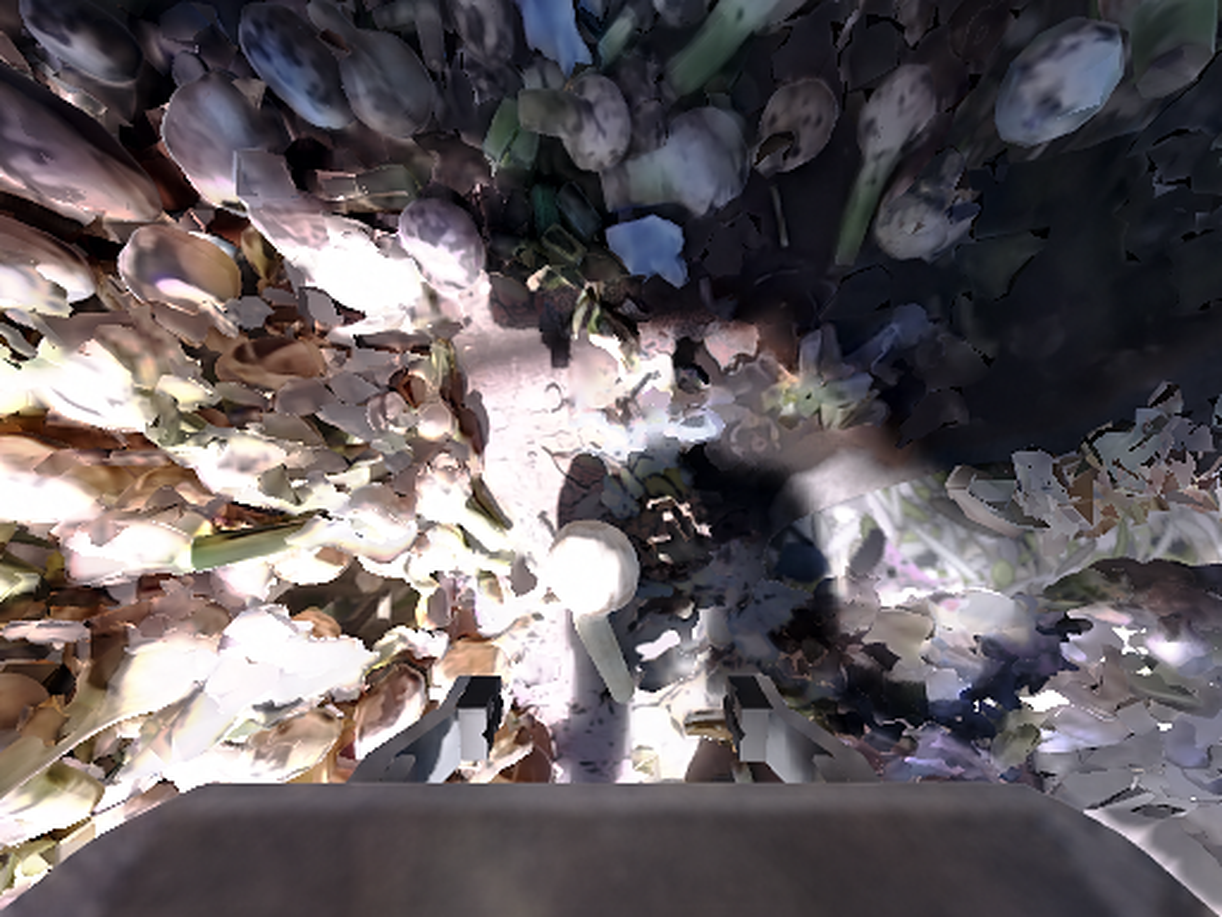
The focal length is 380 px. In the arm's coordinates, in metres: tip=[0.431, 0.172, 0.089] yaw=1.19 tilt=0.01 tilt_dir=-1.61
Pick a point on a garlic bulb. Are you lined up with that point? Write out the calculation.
Garlic bulb: at (390, 101)
Spot straight below the gripper: (613, 569)
Gap right in the picture ≈ -0.136 m
Gap up in the picture ≈ 0.285 m
Picture right, in the arm's axes = (cos(yaw), sin(yaw)) = (cos(1.19), sin(1.19)) = (0.372, 0.928)
Picture up, in the arm's axes = (-sin(yaw), cos(yaw)) = (-0.928, 0.372)
Move = gap right · picture right + gap up · picture up = -0.136 · (0.372, 0.928) + 0.285 · (-0.928, 0.372) = (-0.315, -0.020) m
New position = tip + move = (0.431, 0.172) + (-0.315, -0.020) = (0.116, 0.152) m
Distance to move = √((-0.315)² + (-0.020)²) = 0.316 m
Lined up (within 0.02 m)? 0.316 ≥ 0.02, so no
